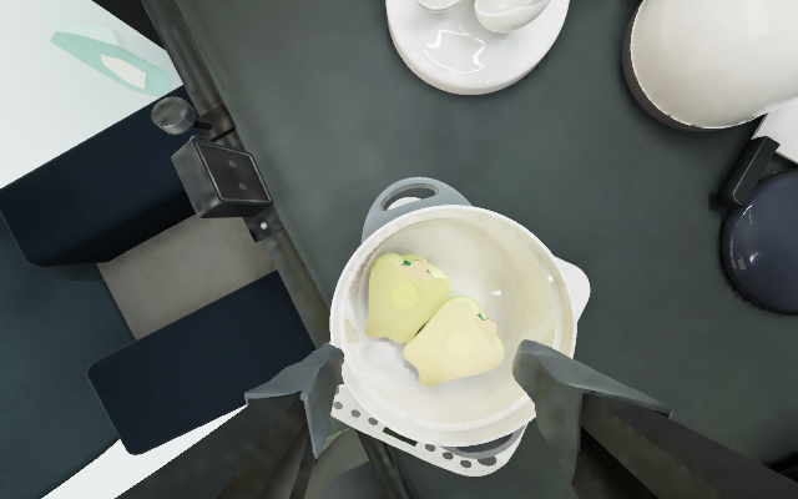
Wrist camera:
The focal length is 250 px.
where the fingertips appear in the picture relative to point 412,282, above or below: Below.
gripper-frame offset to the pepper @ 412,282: 0.2 cm to the left; 0.9 cm up; 6.1 cm forward.
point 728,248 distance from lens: 19.6 cm.
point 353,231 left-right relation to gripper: Left.
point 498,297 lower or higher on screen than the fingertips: Higher.
